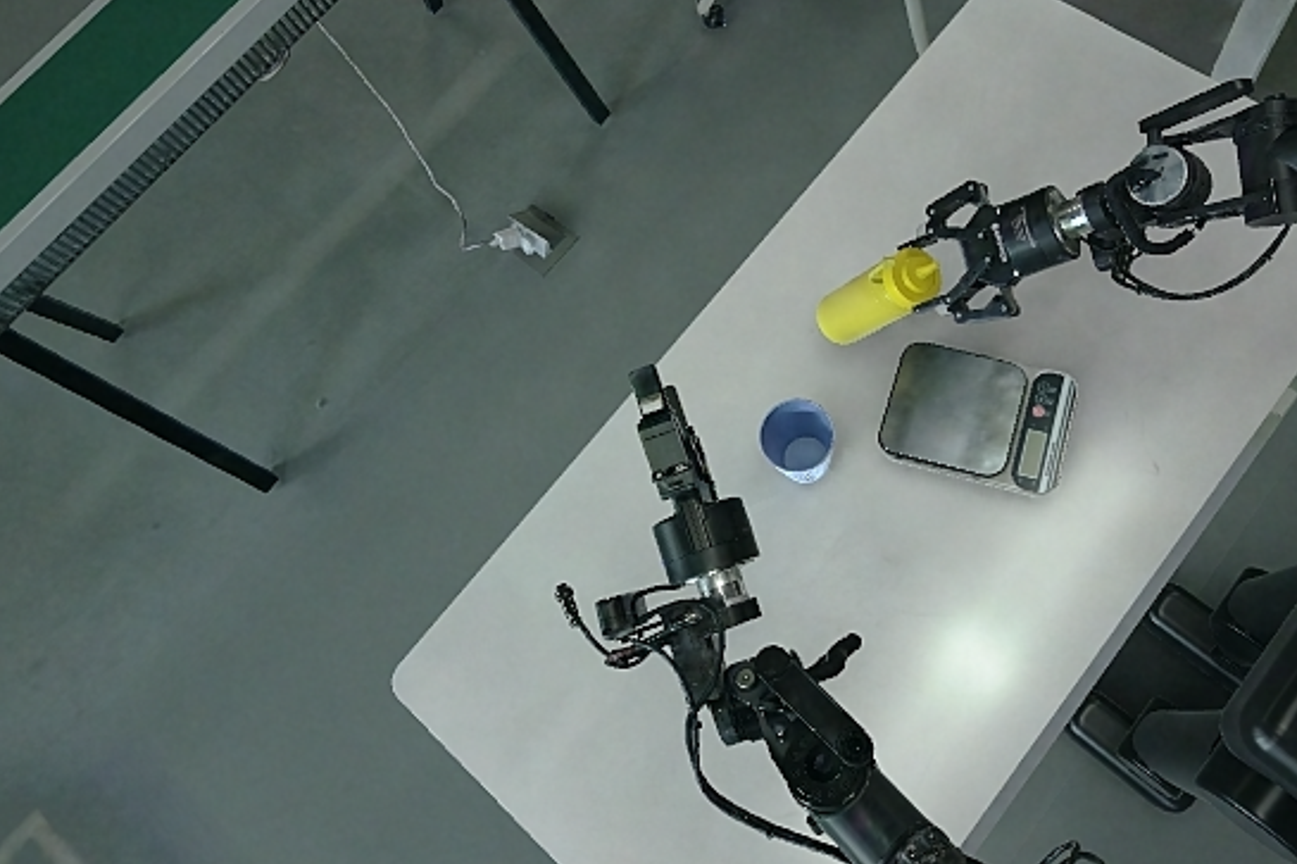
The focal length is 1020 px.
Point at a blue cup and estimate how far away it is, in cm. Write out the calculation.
Position in the image: (798, 453)
Opposite edges: (764, 420), (832, 455)
Apparent size = sqrt((832 - 764)^2 + (455 - 420)^2) = 76 px
Actual size: about 8.7 cm
Distance = focal length * actual size / apparent size = 1020 * 8.7 / 76 = 116.8 cm
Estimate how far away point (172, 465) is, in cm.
216.6
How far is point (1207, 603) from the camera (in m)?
1.770
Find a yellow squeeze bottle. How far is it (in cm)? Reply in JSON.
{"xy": [848, 305], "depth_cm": 111.3}
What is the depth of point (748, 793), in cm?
108.2
